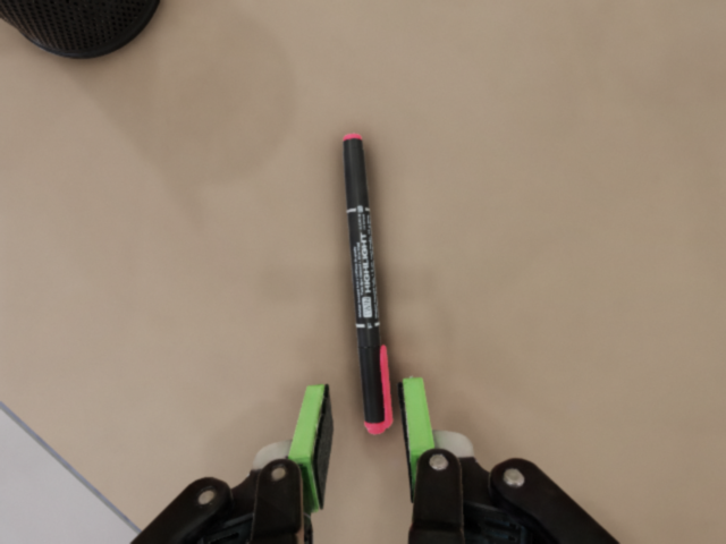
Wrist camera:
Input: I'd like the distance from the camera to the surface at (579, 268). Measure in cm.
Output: 17.7 cm
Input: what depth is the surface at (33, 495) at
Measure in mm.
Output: 1133 mm
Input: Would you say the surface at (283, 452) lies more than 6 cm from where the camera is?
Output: Yes
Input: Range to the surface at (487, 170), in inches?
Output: 7.1 in
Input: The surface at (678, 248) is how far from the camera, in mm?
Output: 175 mm
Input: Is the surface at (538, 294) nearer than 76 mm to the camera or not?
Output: No
